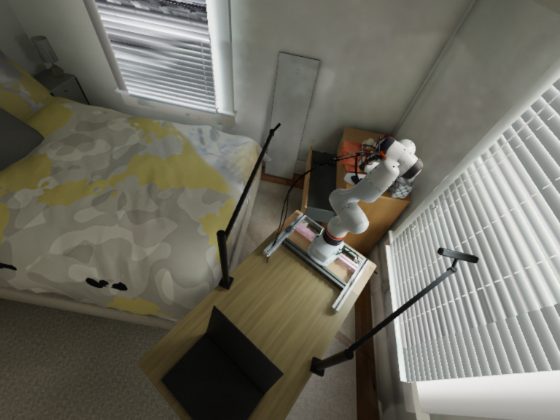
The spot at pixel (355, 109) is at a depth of 2.2 m.
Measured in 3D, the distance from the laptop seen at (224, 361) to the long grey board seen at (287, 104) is 2.0 m.
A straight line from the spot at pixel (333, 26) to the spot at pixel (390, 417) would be 2.7 m long.
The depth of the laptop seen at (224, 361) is 1.1 m.
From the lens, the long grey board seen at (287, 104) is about 2.3 m away.
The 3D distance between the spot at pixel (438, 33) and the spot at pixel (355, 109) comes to 0.7 m.
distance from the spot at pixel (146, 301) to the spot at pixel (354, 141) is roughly 2.0 m
